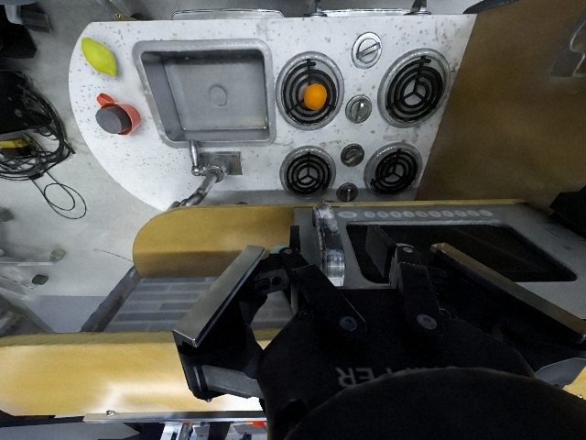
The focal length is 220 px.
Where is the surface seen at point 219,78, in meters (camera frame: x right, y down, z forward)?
(-0.159, -0.305, 0.474)

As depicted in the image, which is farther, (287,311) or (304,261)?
(287,311)

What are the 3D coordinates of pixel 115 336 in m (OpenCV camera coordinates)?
(-0.125, 0.082, 0.155)

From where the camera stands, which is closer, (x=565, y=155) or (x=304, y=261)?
(x=304, y=261)

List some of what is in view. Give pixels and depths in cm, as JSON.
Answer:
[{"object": "stove knob", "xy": [363, 53], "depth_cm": 38.3}, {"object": "lemon", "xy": [98, 59], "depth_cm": 37.1}]

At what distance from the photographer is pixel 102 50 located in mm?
373

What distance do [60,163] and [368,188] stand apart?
4.761ft

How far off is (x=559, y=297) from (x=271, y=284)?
237 mm

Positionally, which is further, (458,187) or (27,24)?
(27,24)

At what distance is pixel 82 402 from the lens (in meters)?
0.21

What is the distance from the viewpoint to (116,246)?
1.39 metres

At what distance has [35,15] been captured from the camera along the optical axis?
2.423ft

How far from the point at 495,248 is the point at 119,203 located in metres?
1.53

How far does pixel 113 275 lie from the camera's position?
1543 millimetres

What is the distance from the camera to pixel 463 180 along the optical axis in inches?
16.00

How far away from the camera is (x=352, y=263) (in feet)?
0.69

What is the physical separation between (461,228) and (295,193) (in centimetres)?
35.2

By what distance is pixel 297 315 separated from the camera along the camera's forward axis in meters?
0.09
